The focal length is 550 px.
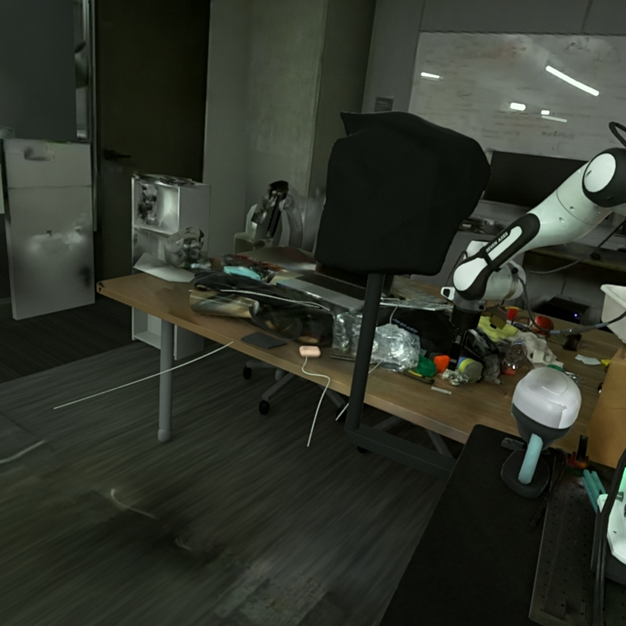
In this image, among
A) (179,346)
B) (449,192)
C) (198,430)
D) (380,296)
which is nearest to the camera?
(449,192)

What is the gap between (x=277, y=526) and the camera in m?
1.956

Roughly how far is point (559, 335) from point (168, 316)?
1.469m

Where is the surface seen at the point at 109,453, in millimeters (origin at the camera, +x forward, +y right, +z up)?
(2240, -834, -576)

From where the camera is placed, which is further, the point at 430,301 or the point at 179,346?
the point at 179,346

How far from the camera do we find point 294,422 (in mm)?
2634

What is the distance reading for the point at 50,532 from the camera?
181.2cm

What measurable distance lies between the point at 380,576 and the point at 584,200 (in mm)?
1337

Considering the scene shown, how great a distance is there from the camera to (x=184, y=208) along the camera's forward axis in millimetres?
2850

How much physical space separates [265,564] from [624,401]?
1.199 m

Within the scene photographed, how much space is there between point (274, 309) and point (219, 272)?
392 millimetres

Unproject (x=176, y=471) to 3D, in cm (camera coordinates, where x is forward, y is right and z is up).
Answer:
(218.2, -54.4, -63.2)

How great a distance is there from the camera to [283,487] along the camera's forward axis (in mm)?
2165

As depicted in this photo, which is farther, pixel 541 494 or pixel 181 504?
pixel 181 504

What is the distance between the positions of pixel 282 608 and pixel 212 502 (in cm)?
52.3

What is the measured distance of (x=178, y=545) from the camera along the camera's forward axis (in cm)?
182.0

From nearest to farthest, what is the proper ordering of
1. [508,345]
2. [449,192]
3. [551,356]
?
1. [449,192]
2. [551,356]
3. [508,345]

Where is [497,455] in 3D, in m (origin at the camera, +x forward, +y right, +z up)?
(1.113, 0.375, -0.289)

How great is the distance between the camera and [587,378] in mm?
1750

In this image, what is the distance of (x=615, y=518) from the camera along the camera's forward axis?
893mm

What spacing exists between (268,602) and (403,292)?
1.165 metres

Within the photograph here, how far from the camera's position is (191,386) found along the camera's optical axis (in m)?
2.853

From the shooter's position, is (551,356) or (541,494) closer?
(541,494)
